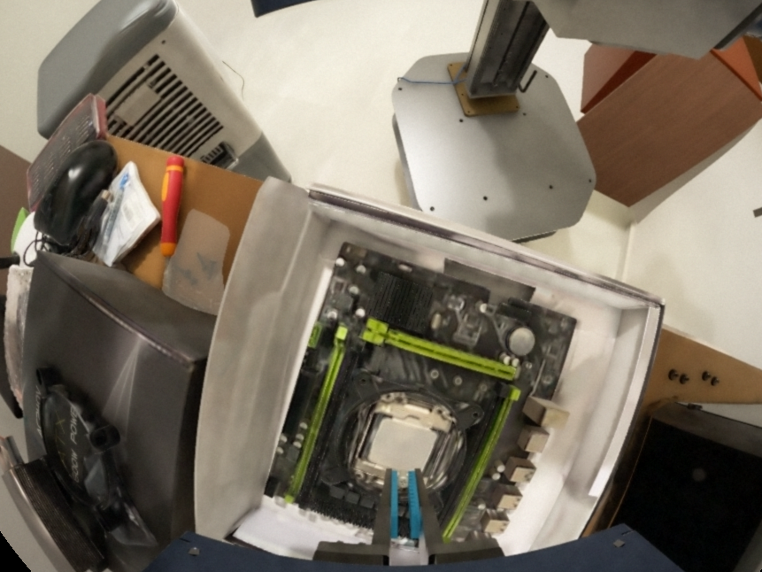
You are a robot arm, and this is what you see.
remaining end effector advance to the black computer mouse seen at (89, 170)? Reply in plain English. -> The black computer mouse seen at (89, 170): 0.024 meters.
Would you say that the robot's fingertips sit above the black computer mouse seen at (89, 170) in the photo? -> No.
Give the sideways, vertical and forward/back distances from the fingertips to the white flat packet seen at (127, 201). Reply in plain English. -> The move is 0.265 meters to the left, 0.196 meters up and 0.052 meters forward.
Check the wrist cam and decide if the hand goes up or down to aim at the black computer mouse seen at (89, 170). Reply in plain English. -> Up, in its own frame.
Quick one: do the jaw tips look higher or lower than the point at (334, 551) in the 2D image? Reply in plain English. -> In the 2D image, the jaw tips appear higher than the point at (334, 551).
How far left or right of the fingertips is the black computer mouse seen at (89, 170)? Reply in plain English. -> Probably 0.310 meters to the left.
